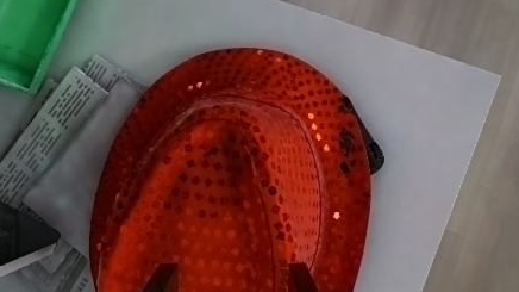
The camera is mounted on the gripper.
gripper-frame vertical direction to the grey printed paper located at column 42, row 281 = down
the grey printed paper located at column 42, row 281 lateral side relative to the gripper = left
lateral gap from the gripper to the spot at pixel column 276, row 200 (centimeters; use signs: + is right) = 2.1
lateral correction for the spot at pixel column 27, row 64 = left
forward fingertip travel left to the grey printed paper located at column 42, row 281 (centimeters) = 18.7
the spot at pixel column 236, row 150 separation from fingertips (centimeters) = 7.8
